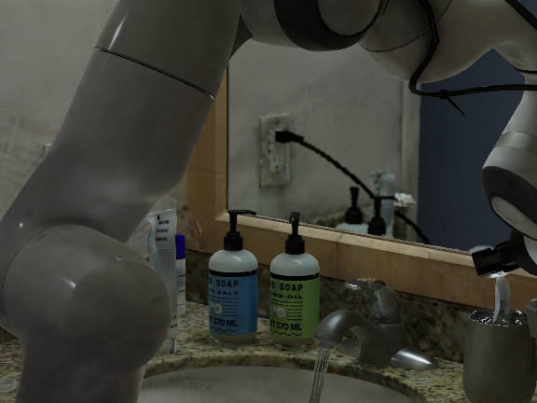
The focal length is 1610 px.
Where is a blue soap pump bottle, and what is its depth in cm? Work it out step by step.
Pixel: (227, 316)
Opposite edges: (233, 251), (233, 344)
Size in pixels = 344 − 251 = 93 px
Actual size ≈ 12.8 cm
Depth = focal length × actual size ÷ size in pixels = 1610 × 12.8 ÷ 93 = 221.6 cm
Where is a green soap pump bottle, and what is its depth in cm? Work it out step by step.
Pixel: (301, 269)
Opposite edges: (293, 347), (295, 254)
Size in pixels = √((295 − 293)² + (347 − 254)²) = 93 px
Actual size ≈ 12.7 cm
Depth = focal length × actual size ÷ size in pixels = 1610 × 12.7 ÷ 93 = 219.9 cm
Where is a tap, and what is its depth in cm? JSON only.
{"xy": [372, 340], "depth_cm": 211.3}
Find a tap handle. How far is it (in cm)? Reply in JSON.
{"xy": [381, 294], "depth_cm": 211.8}
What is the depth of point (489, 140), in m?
2.087
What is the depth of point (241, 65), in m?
2.344
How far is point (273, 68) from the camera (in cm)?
230.6
